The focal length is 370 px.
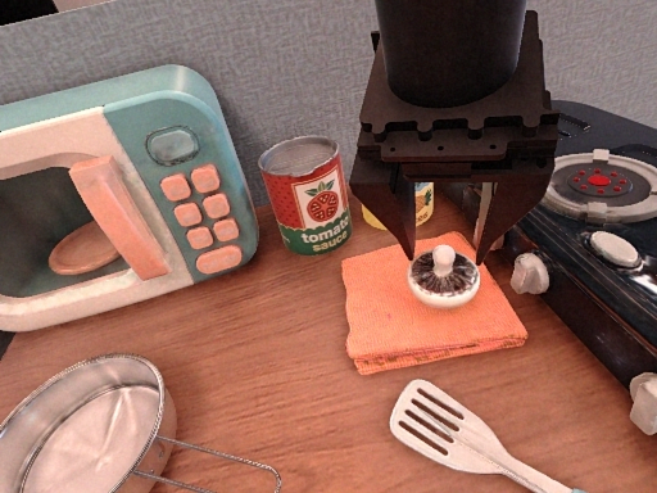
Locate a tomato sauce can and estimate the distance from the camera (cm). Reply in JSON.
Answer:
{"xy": [309, 230], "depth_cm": 30.6}

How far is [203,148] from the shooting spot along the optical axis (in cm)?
25.7

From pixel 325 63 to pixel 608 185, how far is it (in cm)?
24.7

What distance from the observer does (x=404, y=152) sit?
0.525 feet

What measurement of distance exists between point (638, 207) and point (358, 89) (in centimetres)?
24.5

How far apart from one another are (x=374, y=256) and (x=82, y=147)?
21.3 cm

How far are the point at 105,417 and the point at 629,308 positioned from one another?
302 mm

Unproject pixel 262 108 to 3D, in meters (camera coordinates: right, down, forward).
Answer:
(-0.062, -0.130, 0.353)

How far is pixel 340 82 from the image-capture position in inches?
13.98

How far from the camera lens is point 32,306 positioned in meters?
0.296

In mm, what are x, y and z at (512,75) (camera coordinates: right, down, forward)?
(78, -72, 158)

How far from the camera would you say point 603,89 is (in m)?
0.424

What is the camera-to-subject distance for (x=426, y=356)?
0.742 feet

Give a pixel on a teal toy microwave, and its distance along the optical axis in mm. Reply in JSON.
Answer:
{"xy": [84, 171], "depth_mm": 233}

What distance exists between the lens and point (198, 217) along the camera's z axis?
0.922ft

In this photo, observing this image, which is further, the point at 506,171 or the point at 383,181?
the point at 383,181

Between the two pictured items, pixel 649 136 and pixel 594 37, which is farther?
pixel 594 37

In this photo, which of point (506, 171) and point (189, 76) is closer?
point (506, 171)

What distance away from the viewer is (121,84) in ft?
0.906
